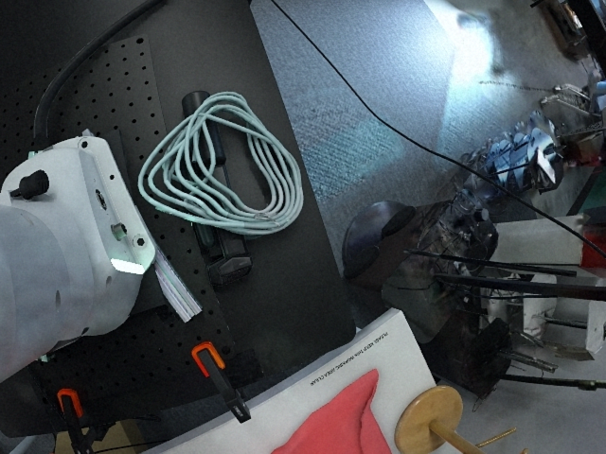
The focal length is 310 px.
[request] Would you say the spot at pixel <326, 96> sits under 3 m away from the camera?
[reply] yes
[request] Give me the depth of the wooden mug tree near <415, 424>.
[reply] 0.476 m
[request] The spot at pixel <271, 349> nearer to the lens than the spot at pixel <573, 354>?
[reply] yes
[request] The spot at pixel <385, 235> is how far from the camera?
[reply] 1.210 m
[request] Range to the spot at pixel <318, 245>?
[reply] 0.400 m
[request] So how far away from us is the spot at pixel <37, 412> in this picture?
[reply] 0.270 m
[request] distance from the wooden mug tree near <415, 424> to the spot at pixel <318, 245>?
[reply] 0.403 m
